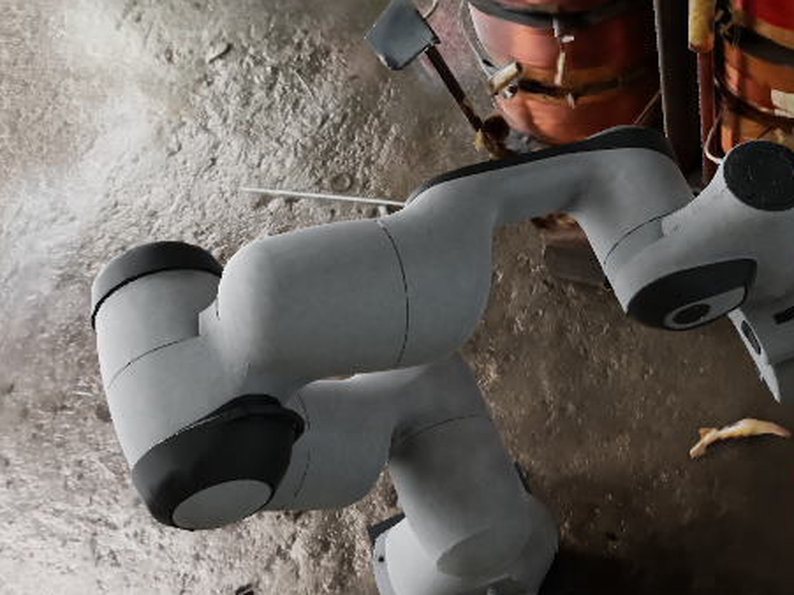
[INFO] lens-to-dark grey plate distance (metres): 1.1
